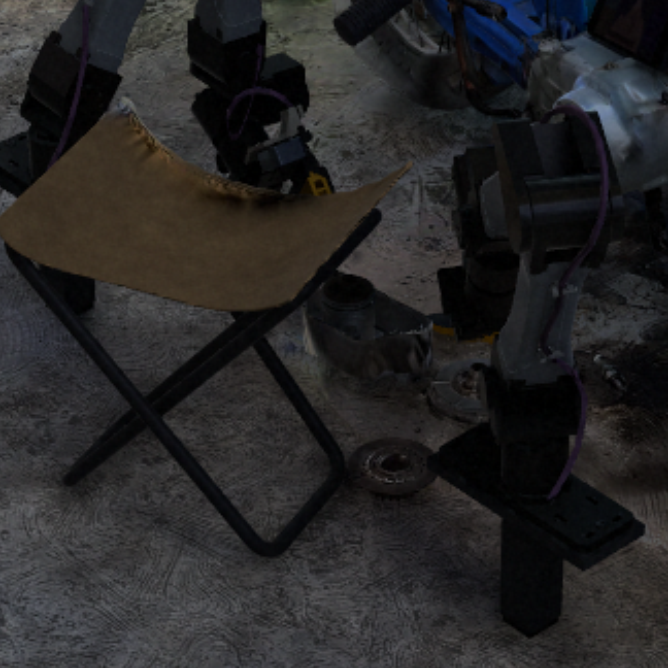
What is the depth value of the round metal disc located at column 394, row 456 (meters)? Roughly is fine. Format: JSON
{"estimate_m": 3.3}
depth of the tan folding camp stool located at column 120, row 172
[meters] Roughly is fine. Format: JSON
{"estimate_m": 3.3}
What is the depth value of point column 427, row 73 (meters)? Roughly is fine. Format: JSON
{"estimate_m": 3.8}
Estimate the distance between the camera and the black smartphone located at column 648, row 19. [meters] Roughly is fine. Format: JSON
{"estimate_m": 3.3}
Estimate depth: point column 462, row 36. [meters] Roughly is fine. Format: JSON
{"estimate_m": 3.4}
